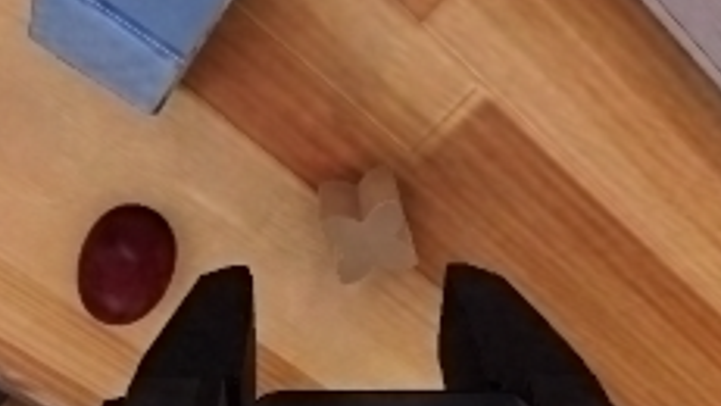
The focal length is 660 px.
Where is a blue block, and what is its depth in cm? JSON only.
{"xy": [157, 4], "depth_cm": 11.8}
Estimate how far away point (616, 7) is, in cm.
19.1
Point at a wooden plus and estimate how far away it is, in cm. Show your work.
Pixel: (366, 210)
Edge pixels: (324, 236), (401, 214)
Size in pixels = sqrt((401 - 324)**2 + (236 - 214)**2) = 80 px
Real size ~ 2.3 cm
Distance = focal length * real size / size in pixels = 660 * 2.3 / 80 = 19.0 cm
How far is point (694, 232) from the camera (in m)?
0.223
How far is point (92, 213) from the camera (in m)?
0.220
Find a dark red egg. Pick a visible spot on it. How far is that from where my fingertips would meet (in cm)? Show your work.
Where the fingertips would meet: at (348, 308), depth ~ 13.8 cm
Dark red egg: at (135, 282), depth ~ 21.4 cm
Ahead = object depth - fingertip depth = 21.4 - 13.8 = 7.6 cm
Right of the fingertips ~ -6.4 cm
Down from the fingertips ~ 0.6 cm
Distance = sqrt(ahead**2 + right**2 + down**2) = sqrt(7.6**2 + (-6.4)**2 + 0.6**2) = 10.0 cm
